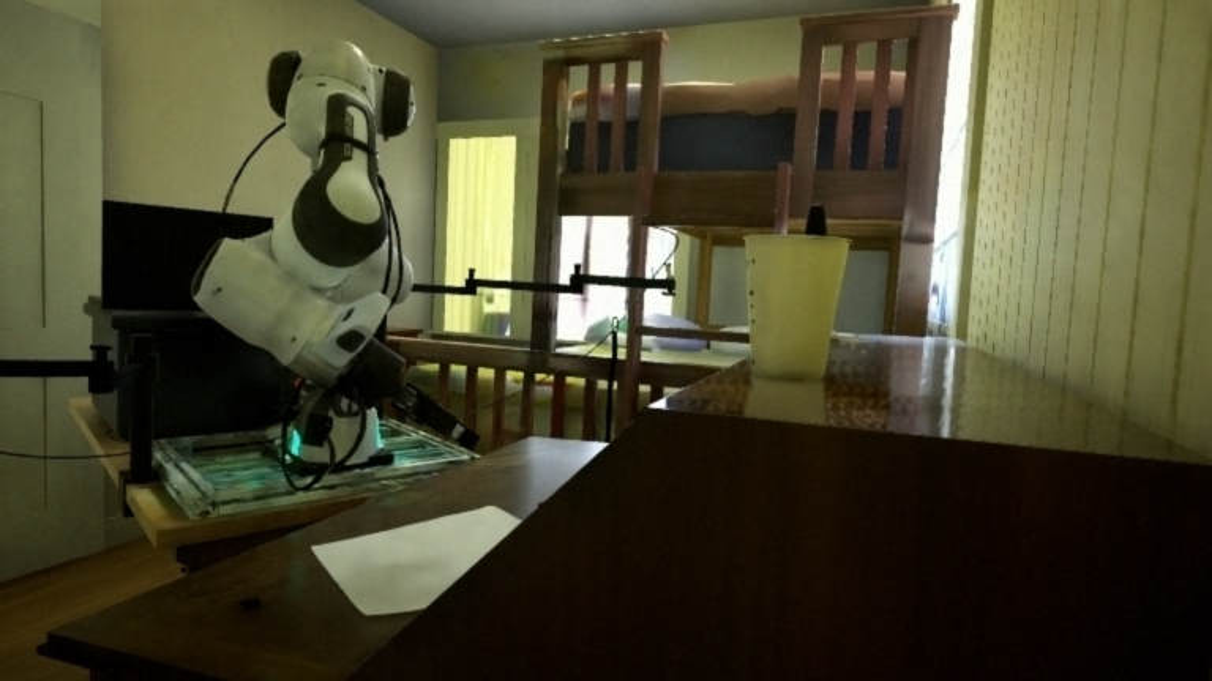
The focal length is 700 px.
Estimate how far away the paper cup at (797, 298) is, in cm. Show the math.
True size: about 11.2 cm
Edges: (797, 235), (797, 377)
Apparent size = 377 - 235 = 142 px
Depth = focal length * true size / apparent size = 700 * 11.2 / 142 = 55.2 cm
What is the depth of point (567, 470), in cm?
123.8
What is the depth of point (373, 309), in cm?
75.8
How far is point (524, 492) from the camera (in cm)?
109.7
